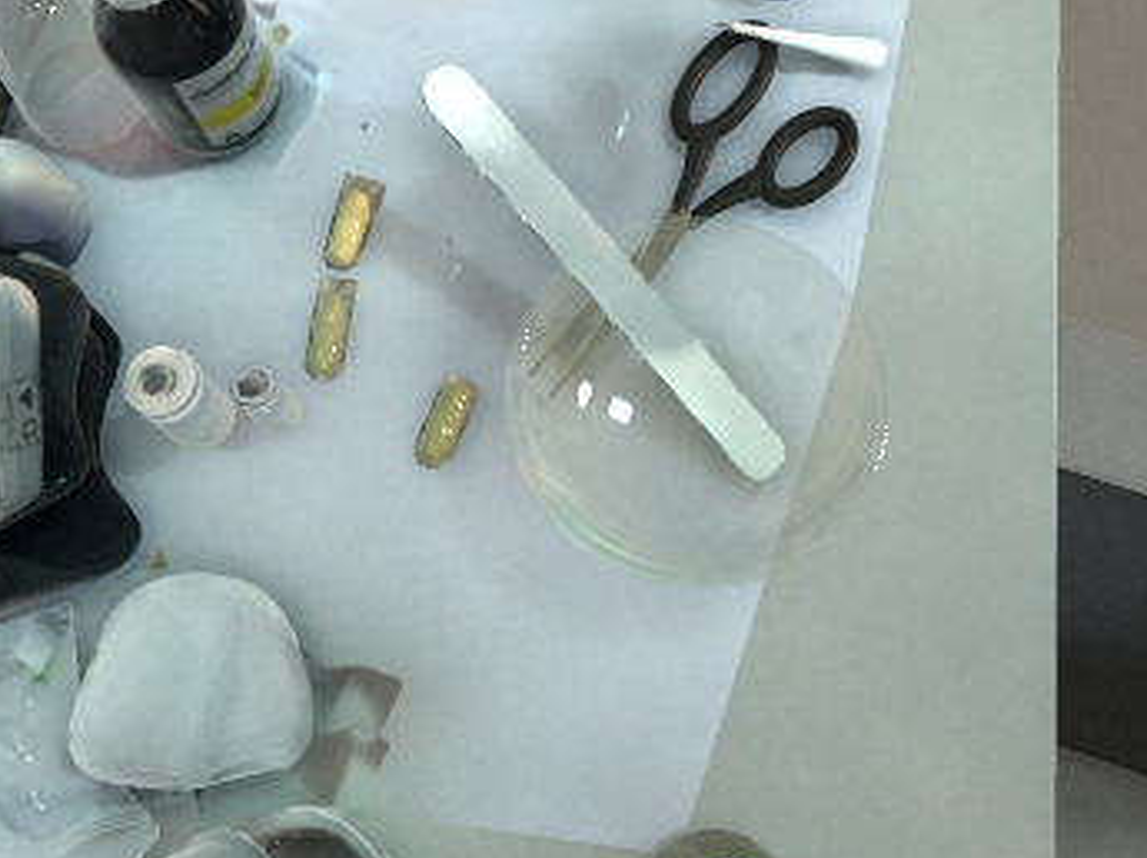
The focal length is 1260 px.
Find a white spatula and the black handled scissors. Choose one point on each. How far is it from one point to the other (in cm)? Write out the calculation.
White spatula: pixel (709, 404), depth ≈ 40.9 cm
Black handled scissors: pixel (743, 191), depth ≈ 45.0 cm
Gap across the image ≈ 7.5 cm
Depth gap = 45.0 − 40.9 = 4.1 cm
Straight-line distance = √(gap across the image² + depth gap²) = √(7.5² + 4.1²) = 8.5 cm
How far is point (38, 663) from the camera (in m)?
0.401
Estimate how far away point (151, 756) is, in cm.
37.6
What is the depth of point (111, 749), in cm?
37.5
